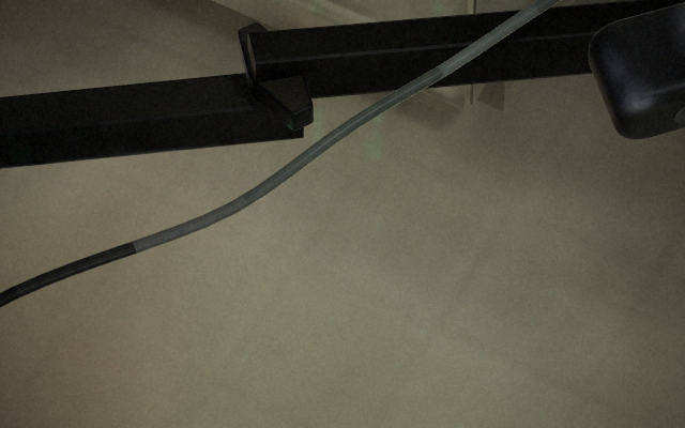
How far are the point at column 73, row 250 and the point at column 653, row 126 from each other in feet? Roughly is fine.
5 feet.
How far are the point at column 116, row 314 and the point at column 665, row 209 from each other in feet? Roughly is fine.
2 feet.
How far are the point at column 623, row 275 and the point at column 50, row 334 from each other in feet? Roughly is fine.
2 feet.
Find the depth of the point at column 498, row 253. Answer in feet. Roughly is fine.
7 feet.
Could you estimate how far the point at column 50, row 334 is from the camera in feet? Roughly is fine.
7 feet.
Which object, the point at column 653, row 126 or the point at column 623, row 275, has more distance to the camera?
The point at column 623, row 275.
Say whether the point at column 73, row 250 is located less than 13 feet from the camera that shot this.
Yes.
How far off is the point at column 665, row 209 from whoever took this picture in feet? Roughly is fine.
7 feet.
